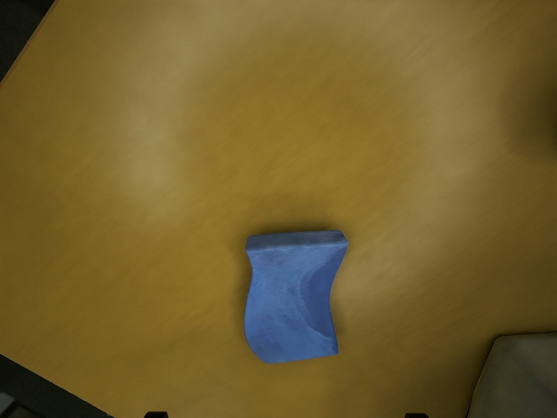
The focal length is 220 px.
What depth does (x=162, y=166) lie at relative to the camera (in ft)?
0.459

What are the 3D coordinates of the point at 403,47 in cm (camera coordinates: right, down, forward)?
(6.8, -8.8, 12.1)

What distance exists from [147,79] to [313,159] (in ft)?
0.346

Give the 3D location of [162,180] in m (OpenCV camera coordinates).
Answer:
(-0.075, -0.018, 0.143)

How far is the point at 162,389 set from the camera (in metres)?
0.206

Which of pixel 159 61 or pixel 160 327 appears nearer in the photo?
pixel 159 61

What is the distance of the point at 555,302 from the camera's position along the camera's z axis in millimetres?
179

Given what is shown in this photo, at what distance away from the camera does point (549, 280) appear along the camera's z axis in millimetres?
172

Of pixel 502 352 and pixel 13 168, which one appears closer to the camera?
pixel 13 168

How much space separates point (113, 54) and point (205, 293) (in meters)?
0.162

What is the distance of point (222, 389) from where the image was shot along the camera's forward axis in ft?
0.680

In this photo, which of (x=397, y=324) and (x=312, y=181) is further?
(x=397, y=324)

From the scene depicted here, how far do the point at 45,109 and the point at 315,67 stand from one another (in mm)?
158

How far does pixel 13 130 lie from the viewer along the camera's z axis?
0.434 ft

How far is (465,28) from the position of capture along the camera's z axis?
119 millimetres

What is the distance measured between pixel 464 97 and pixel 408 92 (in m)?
0.034

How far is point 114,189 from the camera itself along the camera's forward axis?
0.144 m
